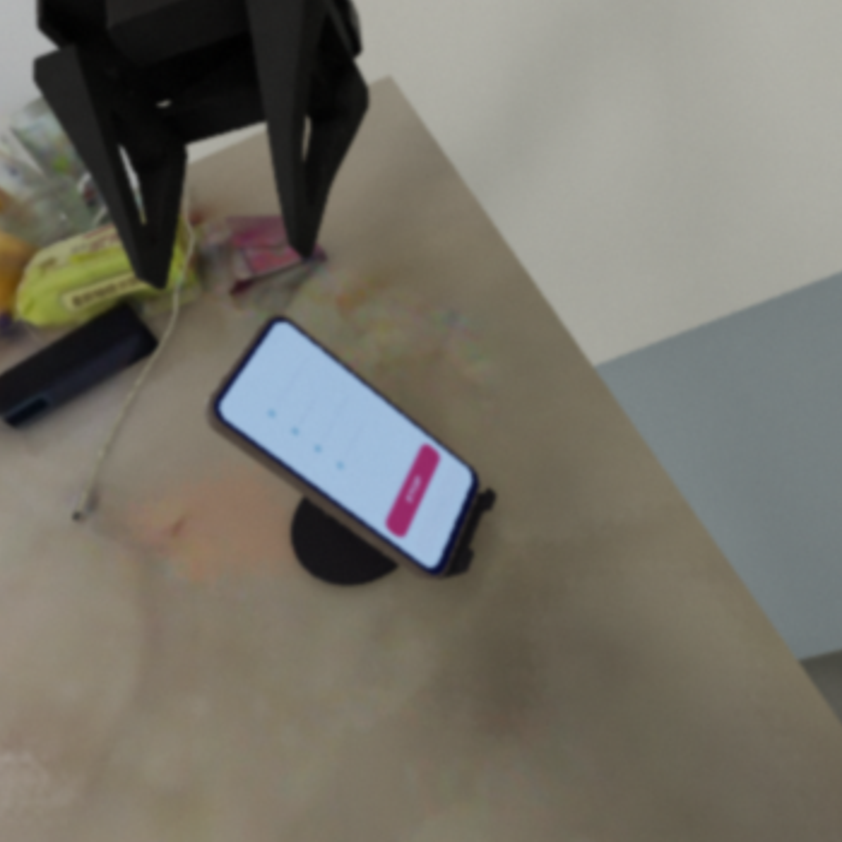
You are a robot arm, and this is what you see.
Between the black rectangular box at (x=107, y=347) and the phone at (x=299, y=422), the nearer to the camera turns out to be the phone.
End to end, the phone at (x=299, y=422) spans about 168 mm.
